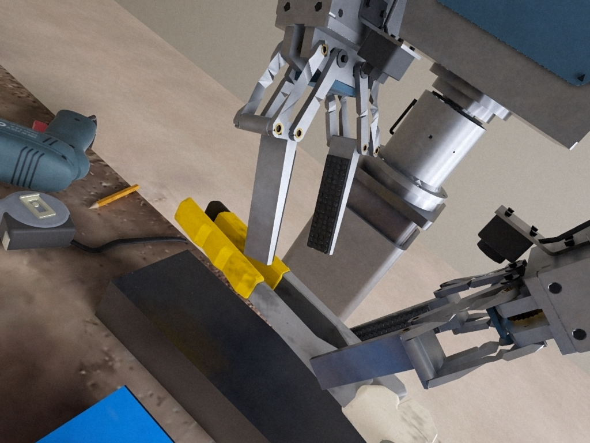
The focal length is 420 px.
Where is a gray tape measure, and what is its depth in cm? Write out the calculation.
Location: (44, 218)
Endpoints: (35, 191), (38, 248)
Span in pixels = √((38 - 35)² + (248 - 191)²) = 57 px
Real span ≈ 5.4 cm
Distance = focal length · real span / span in pixels = 420 · 5.4 / 57 = 39.8 cm
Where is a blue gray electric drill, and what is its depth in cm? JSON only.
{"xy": [56, 165], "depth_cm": 42.5}
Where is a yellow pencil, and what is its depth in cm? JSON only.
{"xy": [117, 195], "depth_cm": 49.6}
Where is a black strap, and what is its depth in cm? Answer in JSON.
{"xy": [78, 244], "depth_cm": 40.2}
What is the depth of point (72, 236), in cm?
39.6
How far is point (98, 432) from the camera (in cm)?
24.9
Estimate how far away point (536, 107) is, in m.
0.468
